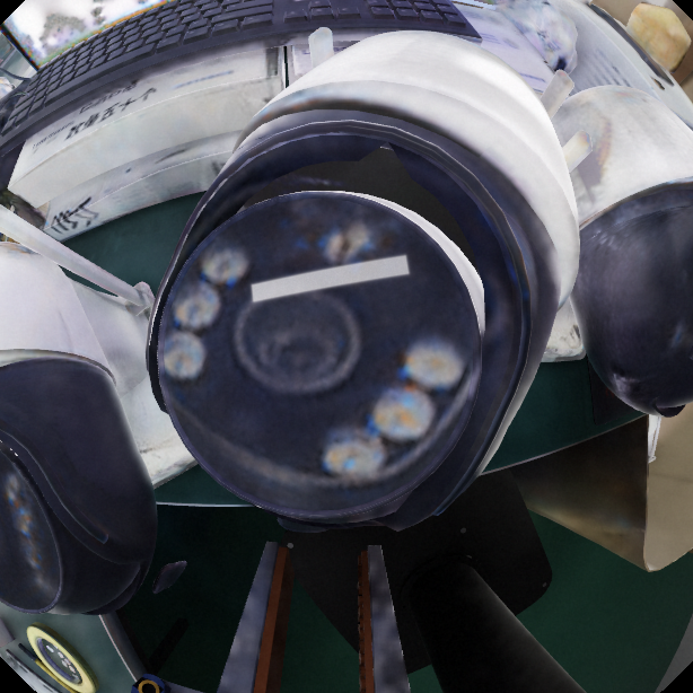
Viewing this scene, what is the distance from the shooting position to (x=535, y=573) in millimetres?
536

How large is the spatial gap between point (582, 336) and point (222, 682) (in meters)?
0.187

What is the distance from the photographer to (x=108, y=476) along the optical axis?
0.079 metres

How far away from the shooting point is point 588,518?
17.13 inches

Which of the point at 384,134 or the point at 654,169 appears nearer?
the point at 384,134

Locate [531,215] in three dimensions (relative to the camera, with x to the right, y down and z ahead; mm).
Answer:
(34, -24, 50)

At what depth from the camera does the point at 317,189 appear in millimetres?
80

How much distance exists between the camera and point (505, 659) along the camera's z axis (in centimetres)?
23.5

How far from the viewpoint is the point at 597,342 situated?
0.111 meters

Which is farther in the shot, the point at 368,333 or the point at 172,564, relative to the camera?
the point at 172,564

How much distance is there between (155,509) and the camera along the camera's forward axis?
0.101 meters

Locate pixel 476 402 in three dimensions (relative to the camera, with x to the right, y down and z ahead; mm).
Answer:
(23, 10, 54)

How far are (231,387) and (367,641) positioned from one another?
0.076m

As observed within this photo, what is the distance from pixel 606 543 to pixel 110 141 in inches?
34.23

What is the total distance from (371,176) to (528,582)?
0.865 meters

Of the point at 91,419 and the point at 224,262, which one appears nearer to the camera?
the point at 224,262

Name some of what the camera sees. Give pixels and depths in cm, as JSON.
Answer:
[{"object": "white carton", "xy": [132, 134], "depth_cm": 16.4}, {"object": "crumpled clear bag", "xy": [542, 29], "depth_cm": 15.9}]

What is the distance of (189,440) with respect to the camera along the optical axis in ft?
0.187
